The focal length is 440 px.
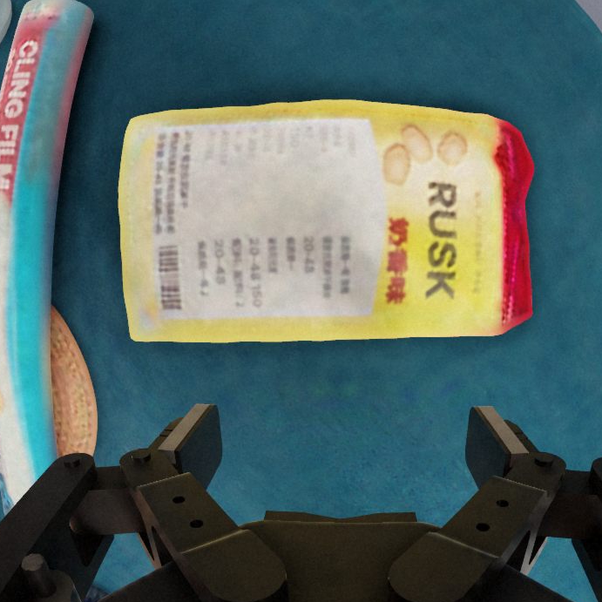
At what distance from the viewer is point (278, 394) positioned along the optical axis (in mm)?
226

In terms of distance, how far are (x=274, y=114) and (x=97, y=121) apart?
11.2cm

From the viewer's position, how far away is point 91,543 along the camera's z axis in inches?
3.62

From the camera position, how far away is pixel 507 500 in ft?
0.230

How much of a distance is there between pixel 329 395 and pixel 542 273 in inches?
5.04

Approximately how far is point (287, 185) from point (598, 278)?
170 mm

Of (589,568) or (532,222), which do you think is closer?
(589,568)

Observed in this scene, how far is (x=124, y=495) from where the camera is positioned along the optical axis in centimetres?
9.6

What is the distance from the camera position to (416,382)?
0.217 m

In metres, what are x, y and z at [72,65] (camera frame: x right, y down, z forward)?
(-0.123, -0.125, 0.189)

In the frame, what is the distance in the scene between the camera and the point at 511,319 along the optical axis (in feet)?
0.626

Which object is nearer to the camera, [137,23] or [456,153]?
[456,153]

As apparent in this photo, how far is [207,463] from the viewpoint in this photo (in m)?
0.130

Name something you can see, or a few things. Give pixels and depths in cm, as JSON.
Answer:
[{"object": "plastic food wrap roll", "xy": [22, 121], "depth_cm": 17.8}, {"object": "yellow snack bag", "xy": [301, 215], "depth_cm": 16.3}]

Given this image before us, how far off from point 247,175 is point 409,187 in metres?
0.063

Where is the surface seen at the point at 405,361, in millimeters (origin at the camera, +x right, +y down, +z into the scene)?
(53, 31, 216)

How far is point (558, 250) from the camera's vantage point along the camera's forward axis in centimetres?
19.7

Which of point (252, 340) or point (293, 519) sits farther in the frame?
point (252, 340)
